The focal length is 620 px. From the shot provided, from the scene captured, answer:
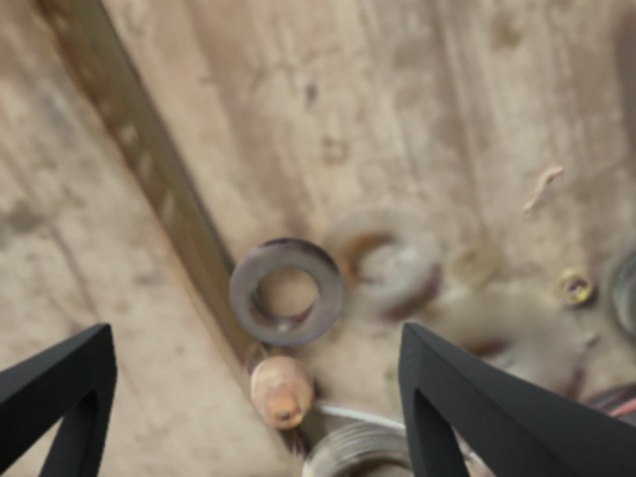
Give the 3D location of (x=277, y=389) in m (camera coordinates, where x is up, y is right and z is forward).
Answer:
(-0.040, -0.011, 0.166)

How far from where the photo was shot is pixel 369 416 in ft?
0.588

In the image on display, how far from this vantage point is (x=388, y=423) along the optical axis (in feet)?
0.591

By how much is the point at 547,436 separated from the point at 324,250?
9.1 cm

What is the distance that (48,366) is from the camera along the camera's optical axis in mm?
94

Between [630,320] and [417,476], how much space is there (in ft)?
0.273

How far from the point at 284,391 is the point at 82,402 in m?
0.062

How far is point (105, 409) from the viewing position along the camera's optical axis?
12.2cm

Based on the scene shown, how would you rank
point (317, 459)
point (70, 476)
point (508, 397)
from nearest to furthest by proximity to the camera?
point (508, 397) < point (70, 476) < point (317, 459)

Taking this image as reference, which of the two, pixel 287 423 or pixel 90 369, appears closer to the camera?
pixel 90 369

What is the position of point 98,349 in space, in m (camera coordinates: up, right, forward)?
(-0.021, -0.042, 0.117)

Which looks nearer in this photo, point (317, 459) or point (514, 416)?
point (514, 416)

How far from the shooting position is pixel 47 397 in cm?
9.2

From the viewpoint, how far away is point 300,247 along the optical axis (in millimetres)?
154

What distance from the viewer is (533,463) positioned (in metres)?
0.072

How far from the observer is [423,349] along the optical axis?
113 millimetres

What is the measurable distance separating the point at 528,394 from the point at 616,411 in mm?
105

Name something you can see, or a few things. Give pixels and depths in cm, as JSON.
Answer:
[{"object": "small washer", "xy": [240, 289], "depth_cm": 15.8}]
